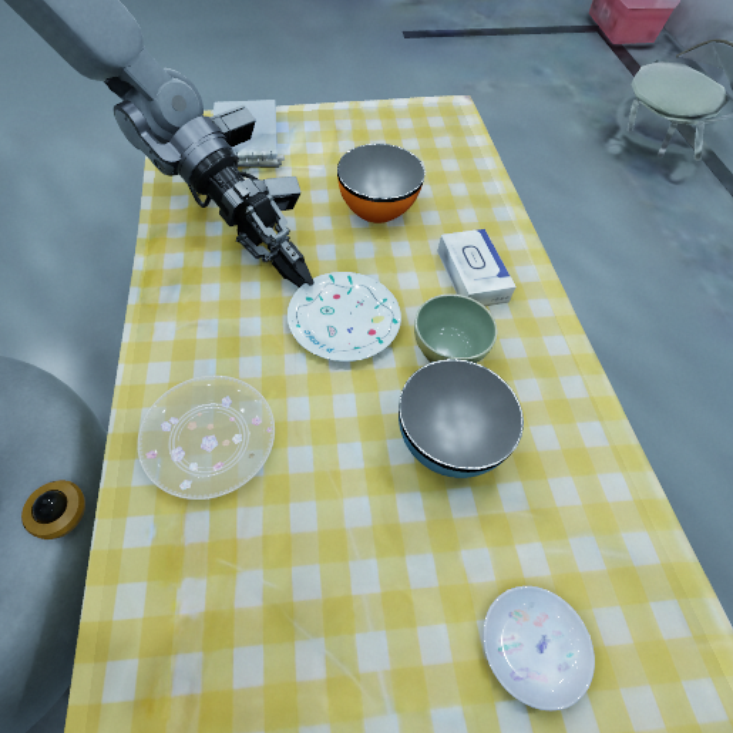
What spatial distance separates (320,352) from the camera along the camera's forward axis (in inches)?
24.87

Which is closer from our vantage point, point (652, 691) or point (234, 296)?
point (652, 691)

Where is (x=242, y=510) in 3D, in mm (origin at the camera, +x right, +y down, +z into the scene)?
(-125, 144, 536)

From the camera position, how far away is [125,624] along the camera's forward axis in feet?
1.552

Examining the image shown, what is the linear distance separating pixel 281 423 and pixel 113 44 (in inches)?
18.19

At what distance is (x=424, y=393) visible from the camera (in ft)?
1.929

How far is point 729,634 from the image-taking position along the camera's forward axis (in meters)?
0.513

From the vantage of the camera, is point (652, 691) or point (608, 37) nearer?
point (652, 691)

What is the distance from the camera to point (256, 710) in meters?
0.448

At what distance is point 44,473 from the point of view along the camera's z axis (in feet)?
2.165

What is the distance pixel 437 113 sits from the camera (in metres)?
0.945

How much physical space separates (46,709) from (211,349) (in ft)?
1.686

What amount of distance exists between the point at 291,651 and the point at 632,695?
0.291m

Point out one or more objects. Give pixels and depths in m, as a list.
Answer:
- small white patterned plate (558, 644): 0.491 m
- clear plate (204, 429): 0.578 m
- white painted plate (330, 323): 0.667 m
- blue steel bowl (433, 404): 0.596 m
- small white box (477, 255): 0.710 m
- green ceramic bowl (441, 326): 0.667 m

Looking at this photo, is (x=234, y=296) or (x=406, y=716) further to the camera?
(x=234, y=296)

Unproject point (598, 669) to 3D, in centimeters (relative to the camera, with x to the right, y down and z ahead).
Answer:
(19.9, 26.1, 48.6)

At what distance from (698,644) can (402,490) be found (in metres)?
0.289

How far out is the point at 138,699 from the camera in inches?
17.50
